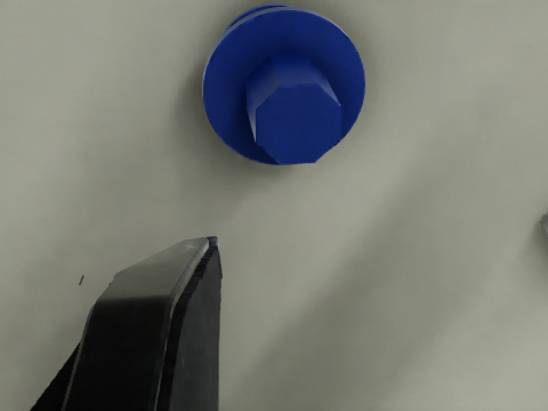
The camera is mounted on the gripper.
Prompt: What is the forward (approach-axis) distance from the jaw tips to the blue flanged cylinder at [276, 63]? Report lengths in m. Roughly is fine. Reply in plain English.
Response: To be level with the blue flanged cylinder at [276, 63], the gripper must still advance 0.02 metres.

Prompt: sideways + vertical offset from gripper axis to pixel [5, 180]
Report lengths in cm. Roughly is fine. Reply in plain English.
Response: In the end effector's frame, pointing the fingers straight at pixel [5, 180] calls for a shift of 6 centimetres to the left and 1 centimetre down.

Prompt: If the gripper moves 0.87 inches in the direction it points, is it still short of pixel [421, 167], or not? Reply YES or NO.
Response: YES

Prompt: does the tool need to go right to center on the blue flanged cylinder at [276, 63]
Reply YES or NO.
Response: NO

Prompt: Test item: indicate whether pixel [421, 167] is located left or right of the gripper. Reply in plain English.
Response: To center on pixel [421, 167], the arm must translate right.

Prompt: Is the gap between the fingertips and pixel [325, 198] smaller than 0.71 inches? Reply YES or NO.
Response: NO

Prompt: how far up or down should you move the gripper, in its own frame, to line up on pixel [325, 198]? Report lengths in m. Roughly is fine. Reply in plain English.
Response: The gripper's vertical error to pixel [325, 198], expressed in its own frame, is 0.02 metres down.

